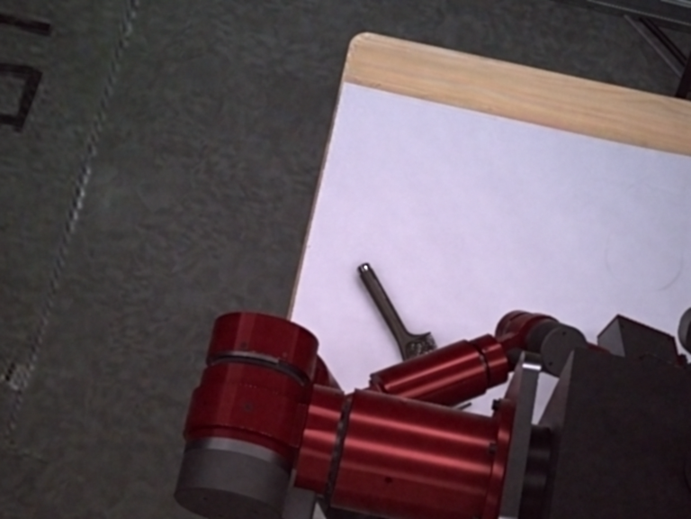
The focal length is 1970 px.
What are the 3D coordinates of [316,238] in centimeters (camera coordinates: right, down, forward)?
(-3.6, -2.6, 243.5)

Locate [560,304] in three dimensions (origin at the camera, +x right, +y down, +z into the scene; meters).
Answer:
(0.264, 0.055, 2.428)

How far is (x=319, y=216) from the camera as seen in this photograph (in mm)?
2450

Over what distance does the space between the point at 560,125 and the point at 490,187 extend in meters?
0.152

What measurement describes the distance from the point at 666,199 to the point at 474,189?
0.808 feet

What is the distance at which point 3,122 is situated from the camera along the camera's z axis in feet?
10.469

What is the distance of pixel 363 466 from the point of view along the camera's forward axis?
5.594ft

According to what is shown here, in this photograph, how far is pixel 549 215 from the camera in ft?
8.152

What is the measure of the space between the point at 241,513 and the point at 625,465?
0.338 metres

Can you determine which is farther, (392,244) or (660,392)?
(392,244)

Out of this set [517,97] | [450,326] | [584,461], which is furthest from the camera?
[517,97]

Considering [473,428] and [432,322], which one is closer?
[473,428]

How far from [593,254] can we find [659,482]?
0.839 metres

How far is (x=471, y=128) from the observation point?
253.5 centimetres

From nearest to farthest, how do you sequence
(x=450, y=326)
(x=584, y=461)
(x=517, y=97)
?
1. (x=584, y=461)
2. (x=450, y=326)
3. (x=517, y=97)

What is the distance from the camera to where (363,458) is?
1704 millimetres

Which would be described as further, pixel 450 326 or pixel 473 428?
pixel 450 326

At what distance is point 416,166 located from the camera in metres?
2.500

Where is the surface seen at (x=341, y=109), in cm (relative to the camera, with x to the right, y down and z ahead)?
(-0.5, -19.2, 252.7)

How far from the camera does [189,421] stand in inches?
68.19

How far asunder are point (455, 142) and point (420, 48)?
0.533 ft

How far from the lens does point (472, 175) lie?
2.502 m

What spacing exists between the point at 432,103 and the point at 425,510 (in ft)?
3.052
